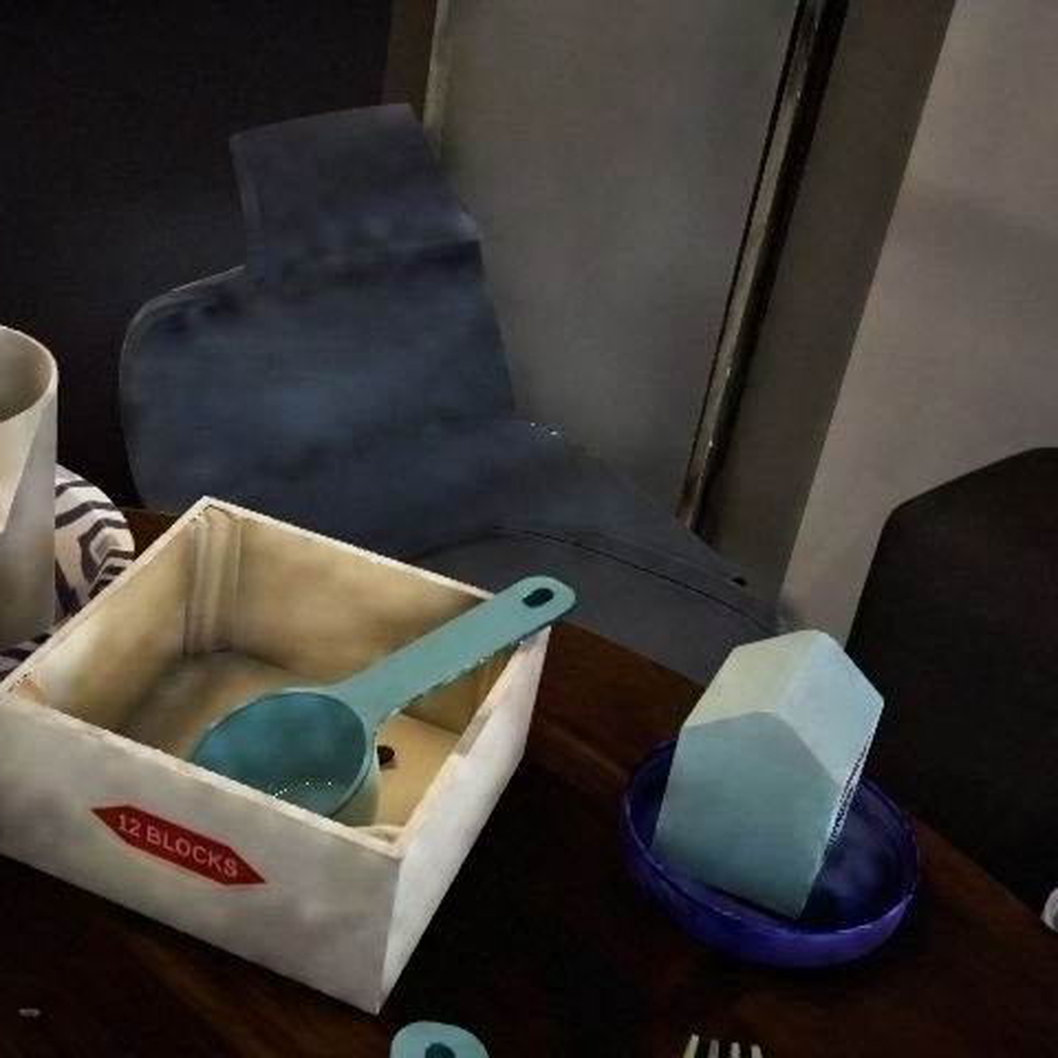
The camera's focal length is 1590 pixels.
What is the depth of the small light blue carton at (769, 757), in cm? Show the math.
Physical span ≈ 8.8 cm
Endpoints: (716, 887), (821, 632)
Span in pixels = √((821 - 716)² + (887 - 632)²) = 276 px
Depth = focal length × physical span / span in pixels = 1590 × 8.8 / 276 = 50.7 cm
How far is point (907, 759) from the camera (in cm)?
150.8
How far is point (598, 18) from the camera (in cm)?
183.0
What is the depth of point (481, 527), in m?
1.885
